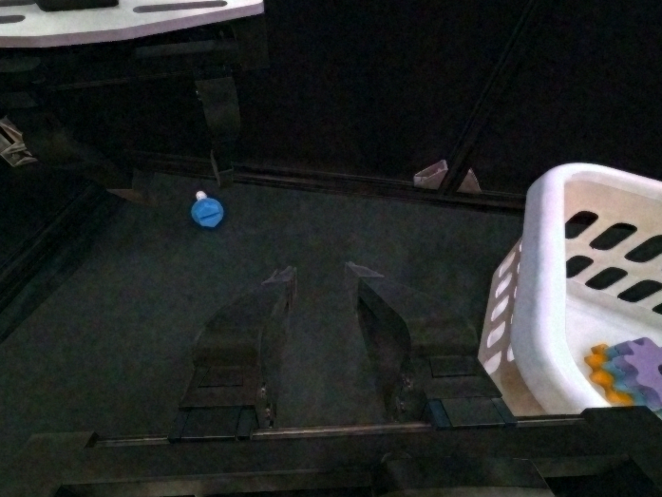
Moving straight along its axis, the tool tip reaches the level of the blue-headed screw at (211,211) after 14.5 centimeters.
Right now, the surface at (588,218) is 37.9 centimeters from the gripper tips.
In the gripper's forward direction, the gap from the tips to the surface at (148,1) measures 3.8 centimeters.
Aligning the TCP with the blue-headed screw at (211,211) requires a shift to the left.
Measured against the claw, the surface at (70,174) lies left.
